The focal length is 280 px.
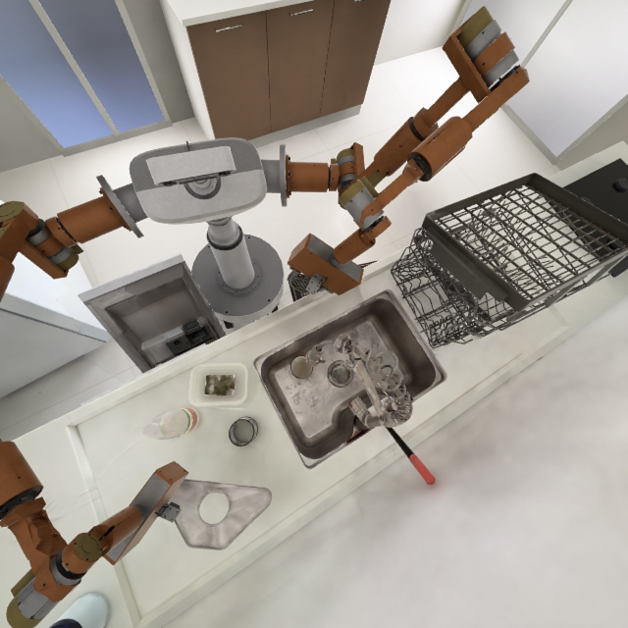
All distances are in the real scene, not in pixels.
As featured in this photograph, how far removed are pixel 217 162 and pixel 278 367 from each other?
0.85m

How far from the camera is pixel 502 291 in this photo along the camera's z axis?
64.0cm

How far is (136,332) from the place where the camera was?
1.35 m

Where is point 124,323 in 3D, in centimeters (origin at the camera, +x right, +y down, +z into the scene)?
(-89.3, 4.4, 130.6)

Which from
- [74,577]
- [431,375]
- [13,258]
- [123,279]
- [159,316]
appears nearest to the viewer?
[74,577]

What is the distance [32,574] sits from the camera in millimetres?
381

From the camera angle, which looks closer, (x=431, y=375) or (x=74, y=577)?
(x=74, y=577)

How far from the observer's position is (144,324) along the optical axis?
4.446 feet

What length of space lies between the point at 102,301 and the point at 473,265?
1.44 metres

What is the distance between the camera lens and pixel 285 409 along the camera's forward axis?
1.14 metres

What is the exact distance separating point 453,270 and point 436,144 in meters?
0.35

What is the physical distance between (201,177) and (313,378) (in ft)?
2.90

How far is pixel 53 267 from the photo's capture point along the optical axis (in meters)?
0.69

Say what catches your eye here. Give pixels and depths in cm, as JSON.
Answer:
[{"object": "grey dishwasher rack", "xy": [445, 244], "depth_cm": 72.8}, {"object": "clear plastic vinegar bottle", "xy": [173, 427], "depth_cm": 70.9}, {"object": "flat grey metal plate", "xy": [187, 497], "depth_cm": 66.8}]

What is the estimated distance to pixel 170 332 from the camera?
1418mm

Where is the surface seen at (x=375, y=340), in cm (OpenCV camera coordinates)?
(28.4, 12.1, 128.7)

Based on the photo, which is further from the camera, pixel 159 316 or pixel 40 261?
pixel 159 316

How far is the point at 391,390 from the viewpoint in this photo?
511 mm
